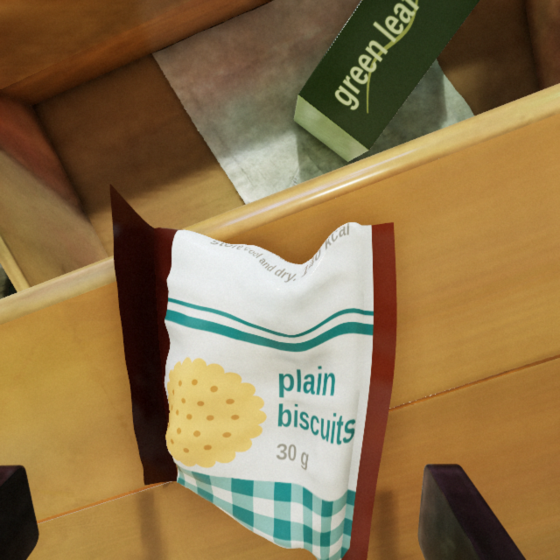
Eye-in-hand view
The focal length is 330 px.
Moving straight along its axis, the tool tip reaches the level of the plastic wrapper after 0.9 centimetres.
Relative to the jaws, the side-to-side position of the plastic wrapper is 1.1 centimetres to the right.
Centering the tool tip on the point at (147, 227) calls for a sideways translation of 2.8 centimetres to the left.
